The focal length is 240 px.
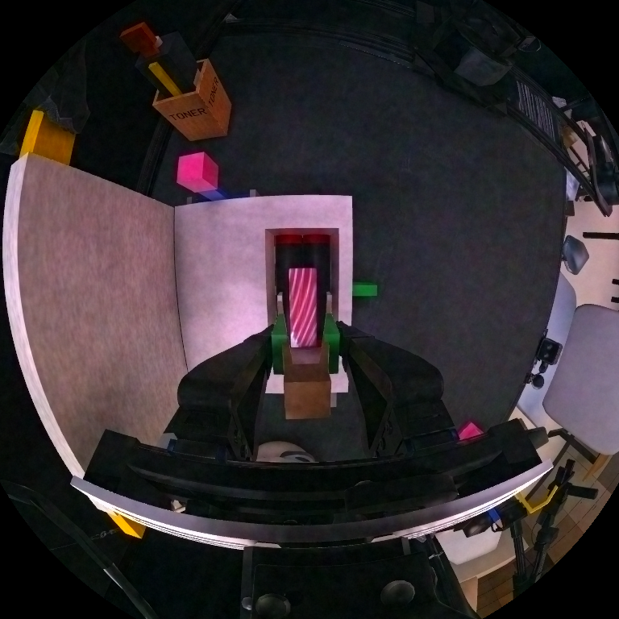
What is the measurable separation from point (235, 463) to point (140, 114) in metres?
0.387

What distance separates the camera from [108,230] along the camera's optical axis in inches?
3.71

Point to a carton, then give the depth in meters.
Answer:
(209,105), 0.185 meters

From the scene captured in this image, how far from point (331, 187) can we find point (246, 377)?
0.879 feet

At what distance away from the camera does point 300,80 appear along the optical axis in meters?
0.241

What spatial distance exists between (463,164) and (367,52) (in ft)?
0.797

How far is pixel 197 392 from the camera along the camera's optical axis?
0.070 meters

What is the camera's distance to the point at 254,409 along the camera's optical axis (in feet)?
0.345

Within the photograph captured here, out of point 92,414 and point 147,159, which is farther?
point 147,159

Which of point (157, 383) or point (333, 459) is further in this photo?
point (333, 459)

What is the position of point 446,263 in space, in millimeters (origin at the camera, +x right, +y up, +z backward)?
(191, 65, -302)

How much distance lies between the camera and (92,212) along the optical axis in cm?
7.9

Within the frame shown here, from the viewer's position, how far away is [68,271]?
0.068 metres

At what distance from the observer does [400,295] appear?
310mm

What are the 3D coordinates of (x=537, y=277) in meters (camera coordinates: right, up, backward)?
(0.421, 0.059, -0.308)

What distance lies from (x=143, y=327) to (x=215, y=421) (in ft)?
0.354

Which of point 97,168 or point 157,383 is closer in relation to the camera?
point 157,383

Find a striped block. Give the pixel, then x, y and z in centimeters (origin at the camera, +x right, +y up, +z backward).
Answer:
[305, 315], at (-0.3, -0.6, -23.3)

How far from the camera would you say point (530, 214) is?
0.932ft
